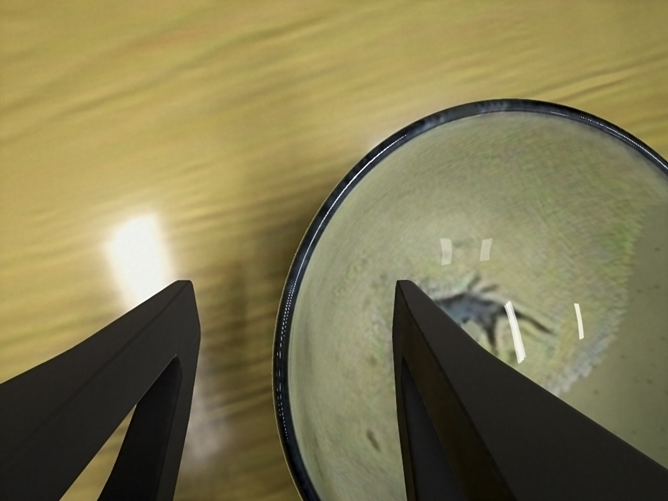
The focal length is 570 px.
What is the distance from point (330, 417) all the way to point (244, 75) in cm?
10.7

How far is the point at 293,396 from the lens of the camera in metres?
0.121

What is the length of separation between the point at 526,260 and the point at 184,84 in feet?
0.387

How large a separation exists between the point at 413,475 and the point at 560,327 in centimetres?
10.0

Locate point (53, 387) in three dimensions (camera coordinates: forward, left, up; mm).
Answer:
(63, 31, -15)

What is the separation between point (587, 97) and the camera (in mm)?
198

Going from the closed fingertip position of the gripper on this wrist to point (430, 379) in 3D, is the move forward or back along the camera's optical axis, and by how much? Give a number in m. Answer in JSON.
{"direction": "back", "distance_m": 0.036}

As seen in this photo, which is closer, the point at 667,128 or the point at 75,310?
the point at 75,310

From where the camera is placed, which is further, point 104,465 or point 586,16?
point 586,16

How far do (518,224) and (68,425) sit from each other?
137 millimetres

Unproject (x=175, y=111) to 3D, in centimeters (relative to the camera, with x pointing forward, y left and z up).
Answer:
(17.4, 4.9, 4.3)

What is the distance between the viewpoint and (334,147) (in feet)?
0.597

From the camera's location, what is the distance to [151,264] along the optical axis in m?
0.171

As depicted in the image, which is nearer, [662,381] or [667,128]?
[662,381]

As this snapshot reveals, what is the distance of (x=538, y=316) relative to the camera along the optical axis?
0.173 metres

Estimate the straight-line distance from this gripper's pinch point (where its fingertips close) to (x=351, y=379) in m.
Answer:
0.058

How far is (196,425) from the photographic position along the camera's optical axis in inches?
6.73

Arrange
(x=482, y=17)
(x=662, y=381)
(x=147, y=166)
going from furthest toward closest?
(x=482, y=17)
(x=147, y=166)
(x=662, y=381)

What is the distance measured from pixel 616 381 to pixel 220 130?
138mm

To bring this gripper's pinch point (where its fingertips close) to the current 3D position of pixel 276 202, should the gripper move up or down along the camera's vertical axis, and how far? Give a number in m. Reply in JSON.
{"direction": "up", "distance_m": 0.026}

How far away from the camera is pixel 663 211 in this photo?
142 mm

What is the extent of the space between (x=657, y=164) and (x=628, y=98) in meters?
0.080

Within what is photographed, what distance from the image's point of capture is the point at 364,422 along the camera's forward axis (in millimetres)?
158

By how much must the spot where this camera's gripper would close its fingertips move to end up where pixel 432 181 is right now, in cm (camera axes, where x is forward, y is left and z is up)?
(4.5, -3.5, 3.0)

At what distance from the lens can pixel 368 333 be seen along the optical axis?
16.5cm

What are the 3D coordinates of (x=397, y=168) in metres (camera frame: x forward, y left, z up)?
(0.138, -0.016, 0.020)

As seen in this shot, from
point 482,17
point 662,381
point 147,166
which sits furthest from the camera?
point 482,17
